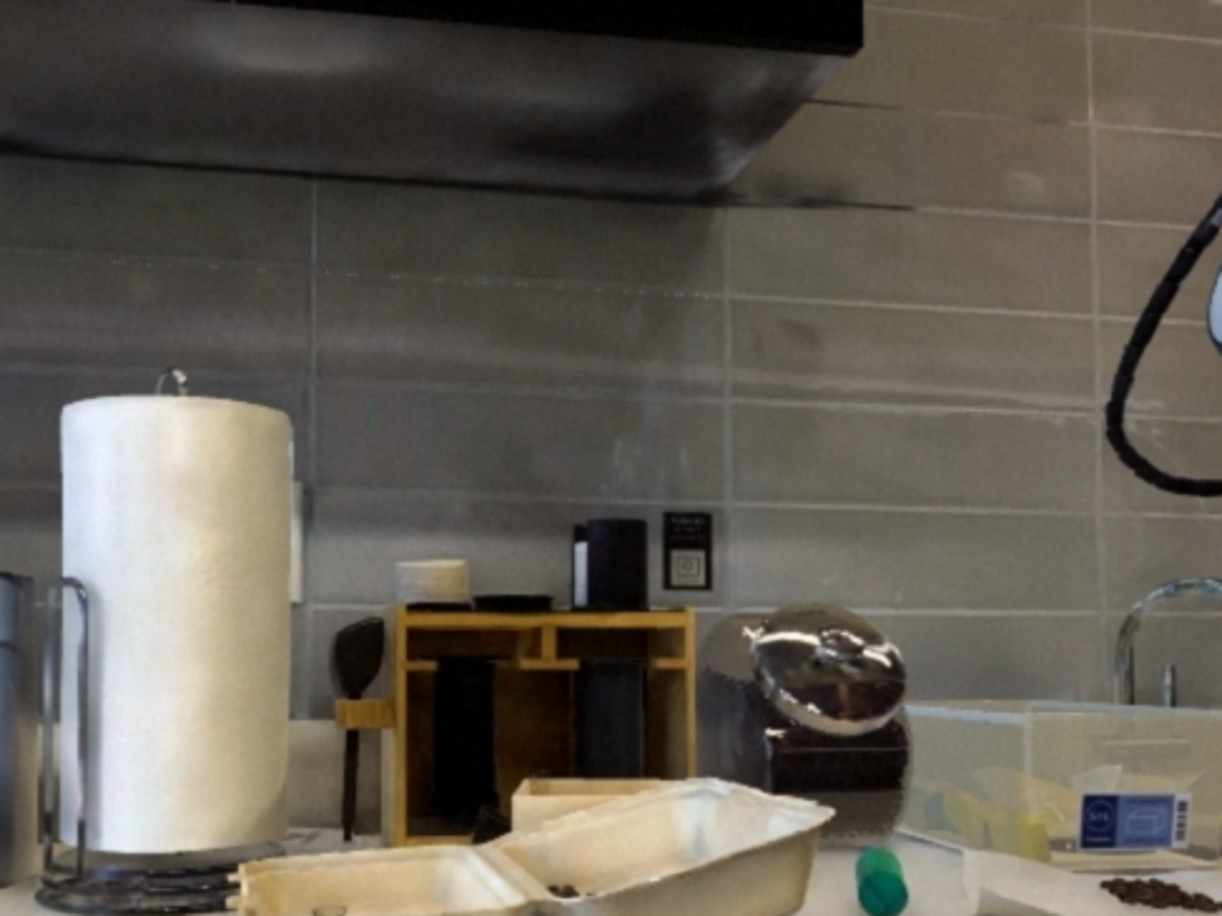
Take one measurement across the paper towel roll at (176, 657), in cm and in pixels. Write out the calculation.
Real size ≈ 28.0 cm
Edges: (176, 396), (176, 850)
Apparent size = 850 - 396 = 454 px
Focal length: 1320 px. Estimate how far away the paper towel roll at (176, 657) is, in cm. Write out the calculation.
Distance from the camera = focal length × real size / apparent size = 1320 × 28.0 / 454 = 81.4 cm
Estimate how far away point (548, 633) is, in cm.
109.6
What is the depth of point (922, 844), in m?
1.110
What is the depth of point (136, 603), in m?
0.811
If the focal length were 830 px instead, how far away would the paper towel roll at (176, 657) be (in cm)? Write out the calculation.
Distance from the camera = focal length × real size / apparent size = 830 × 28.0 / 454 = 51.2 cm
